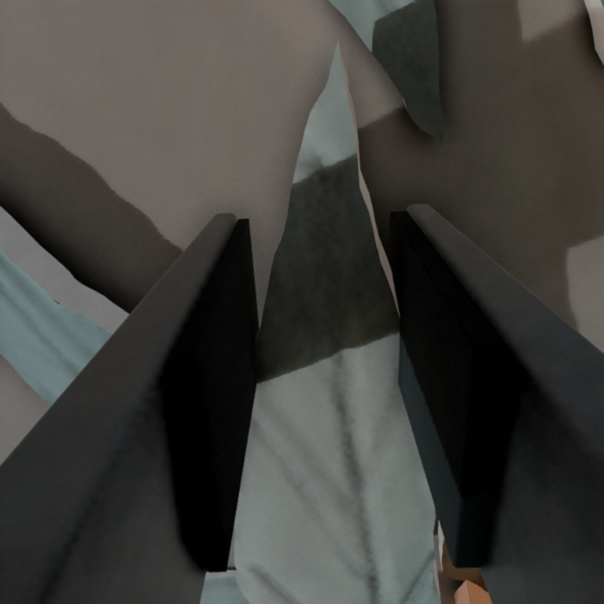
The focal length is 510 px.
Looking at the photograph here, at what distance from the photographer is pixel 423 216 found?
84 millimetres

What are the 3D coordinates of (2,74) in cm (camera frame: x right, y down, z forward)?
(-5.8, -4.4, 9.9)

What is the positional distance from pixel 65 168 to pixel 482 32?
8.7cm

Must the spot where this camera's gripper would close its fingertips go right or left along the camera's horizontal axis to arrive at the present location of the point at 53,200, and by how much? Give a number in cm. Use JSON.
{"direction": "left", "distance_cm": 5.7}

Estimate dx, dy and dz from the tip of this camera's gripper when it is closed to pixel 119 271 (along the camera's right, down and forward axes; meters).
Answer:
(-0.046, -0.004, 0.018)

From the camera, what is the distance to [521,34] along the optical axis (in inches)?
3.74

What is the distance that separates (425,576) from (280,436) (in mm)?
46

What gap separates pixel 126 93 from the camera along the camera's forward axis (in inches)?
3.94

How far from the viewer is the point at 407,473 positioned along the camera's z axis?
97 millimetres

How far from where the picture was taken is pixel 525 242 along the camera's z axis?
0.112 metres

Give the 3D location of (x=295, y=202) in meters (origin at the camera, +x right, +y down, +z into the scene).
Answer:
(-0.001, -0.016, 0.080)

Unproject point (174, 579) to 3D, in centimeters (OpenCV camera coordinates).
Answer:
(-1.1, 2.5, 4.6)

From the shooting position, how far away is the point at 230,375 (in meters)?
0.066

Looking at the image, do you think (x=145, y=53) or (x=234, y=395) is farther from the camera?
(x=145, y=53)

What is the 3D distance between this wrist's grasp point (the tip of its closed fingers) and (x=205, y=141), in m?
0.038

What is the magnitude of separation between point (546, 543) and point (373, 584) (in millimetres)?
78

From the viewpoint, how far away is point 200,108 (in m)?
0.101

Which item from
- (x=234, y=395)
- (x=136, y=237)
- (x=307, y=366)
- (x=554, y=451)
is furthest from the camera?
(x=136, y=237)

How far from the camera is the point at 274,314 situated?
0.289 ft

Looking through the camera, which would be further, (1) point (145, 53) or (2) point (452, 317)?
(1) point (145, 53)

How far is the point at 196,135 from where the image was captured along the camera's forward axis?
0.339ft

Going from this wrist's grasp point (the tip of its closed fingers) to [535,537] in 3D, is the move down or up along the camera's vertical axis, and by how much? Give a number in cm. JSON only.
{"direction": "down", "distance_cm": 2.2}

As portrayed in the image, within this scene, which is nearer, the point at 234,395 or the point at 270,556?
the point at 234,395

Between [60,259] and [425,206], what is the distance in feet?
0.264

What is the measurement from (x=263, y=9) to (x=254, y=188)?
0.033 m

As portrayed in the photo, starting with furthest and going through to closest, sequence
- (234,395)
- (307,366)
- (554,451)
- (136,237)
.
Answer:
(136,237) → (307,366) → (234,395) → (554,451)

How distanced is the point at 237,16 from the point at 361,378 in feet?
0.230
